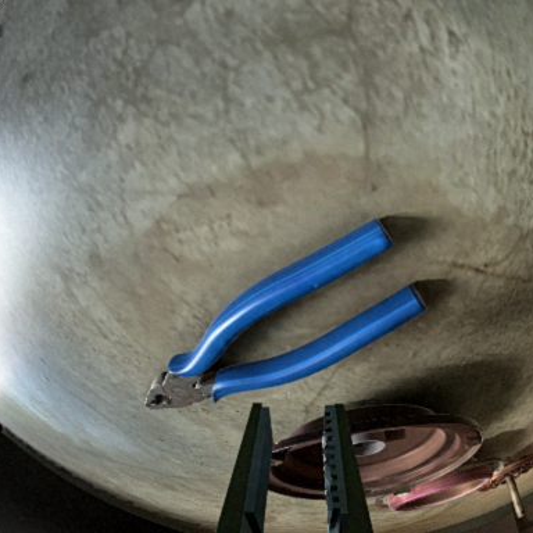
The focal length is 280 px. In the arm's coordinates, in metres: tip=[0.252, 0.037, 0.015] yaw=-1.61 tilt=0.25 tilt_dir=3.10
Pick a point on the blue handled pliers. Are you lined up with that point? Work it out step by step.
Blue handled pliers: at (189, 389)
Where the gripper would land: (300, 333)
Error right in the image ≈ -0.071 m
Error up in the image ≈ -0.042 m
Image right, in the arm's axes = (cos(yaw), sin(yaw)) = (cos(-1.61), sin(-1.61)) = (-0.039, -0.999)
Image up, in the arm's axes = (-sin(yaw), cos(yaw)) = (0.999, -0.039)
Move = error right × image right + error up × image up = -0.071 × (-0.039, -0.999) + (-0.042) × (0.999, -0.039) = (-0.039, 0.073) m
New position = tip + move = (0.252, 0.037) + (-0.039, 0.073) = (0.213, 0.110) m
Length of the move = √((-0.039)² + 0.073²) = 0.083 m
Lined up (within 0.02 m)? 0.083 ≥ 0.02, so no
